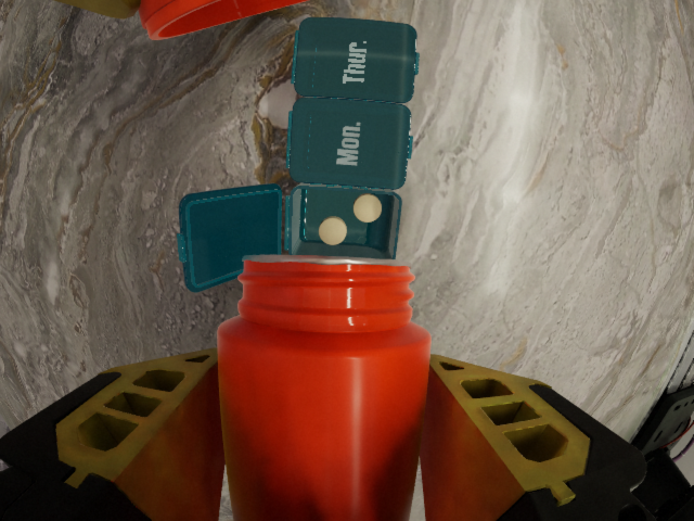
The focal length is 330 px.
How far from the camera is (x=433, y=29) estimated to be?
0.350 feet

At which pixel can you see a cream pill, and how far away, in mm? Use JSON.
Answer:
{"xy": [331, 237], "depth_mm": 127}

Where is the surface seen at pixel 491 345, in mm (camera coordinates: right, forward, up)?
(75, 155, -44)

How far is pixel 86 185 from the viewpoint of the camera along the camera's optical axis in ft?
0.421

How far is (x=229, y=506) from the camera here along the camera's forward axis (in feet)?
0.715

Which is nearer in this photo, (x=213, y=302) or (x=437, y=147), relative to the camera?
(x=437, y=147)

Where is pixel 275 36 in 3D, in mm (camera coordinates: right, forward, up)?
(-28, 109, 90)

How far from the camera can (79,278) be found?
146 millimetres

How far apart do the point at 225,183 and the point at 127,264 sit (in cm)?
7.1

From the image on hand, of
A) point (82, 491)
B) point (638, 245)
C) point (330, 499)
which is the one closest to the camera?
point (82, 491)

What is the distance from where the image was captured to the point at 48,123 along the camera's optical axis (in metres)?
0.116

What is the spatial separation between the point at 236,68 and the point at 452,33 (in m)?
0.089

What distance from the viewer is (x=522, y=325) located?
15.1 cm

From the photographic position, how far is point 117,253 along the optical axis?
0.461ft

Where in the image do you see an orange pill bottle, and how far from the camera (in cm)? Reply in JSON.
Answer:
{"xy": [333, 345], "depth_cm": 5.6}

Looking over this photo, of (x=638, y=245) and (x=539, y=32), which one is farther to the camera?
(x=638, y=245)

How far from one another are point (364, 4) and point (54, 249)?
207 mm

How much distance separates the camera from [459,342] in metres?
0.154

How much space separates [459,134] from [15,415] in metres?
0.495
